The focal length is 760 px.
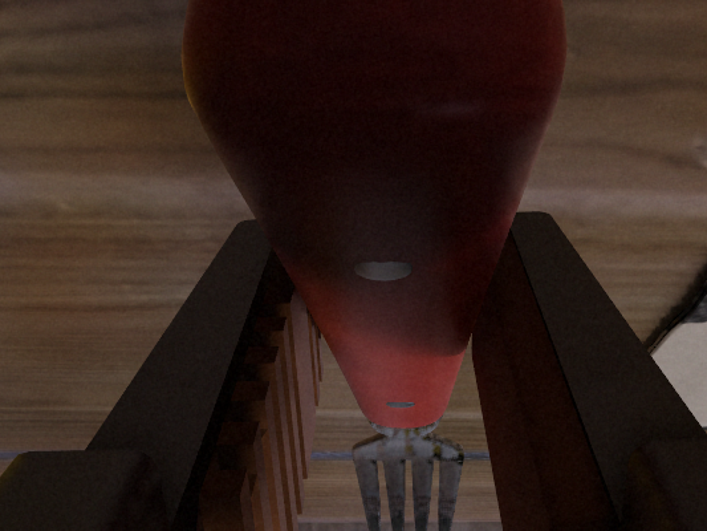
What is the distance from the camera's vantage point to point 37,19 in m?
0.11

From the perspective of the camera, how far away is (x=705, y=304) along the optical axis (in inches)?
7.78

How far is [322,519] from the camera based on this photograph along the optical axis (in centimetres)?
61.1

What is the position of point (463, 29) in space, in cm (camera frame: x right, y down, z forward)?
(0.4, -0.9, 2.8)

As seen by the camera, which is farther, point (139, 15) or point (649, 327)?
point (649, 327)

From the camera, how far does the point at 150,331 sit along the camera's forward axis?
23.0 centimetres

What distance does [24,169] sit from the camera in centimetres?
15.1

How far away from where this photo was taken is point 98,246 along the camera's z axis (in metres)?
0.18

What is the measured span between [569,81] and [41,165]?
0.327ft

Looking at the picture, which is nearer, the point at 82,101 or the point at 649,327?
the point at 82,101

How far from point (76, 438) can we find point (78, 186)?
233mm

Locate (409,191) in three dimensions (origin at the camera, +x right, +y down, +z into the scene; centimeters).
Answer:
(0.2, -0.3, 3.3)

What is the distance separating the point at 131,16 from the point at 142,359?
0.16m

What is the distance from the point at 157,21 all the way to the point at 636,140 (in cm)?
8.7

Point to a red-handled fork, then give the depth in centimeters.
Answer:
(341, 185), 3.2 centimeters

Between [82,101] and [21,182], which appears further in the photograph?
[21,182]

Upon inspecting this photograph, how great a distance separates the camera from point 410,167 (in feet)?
0.10

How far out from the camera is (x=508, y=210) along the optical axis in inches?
1.59
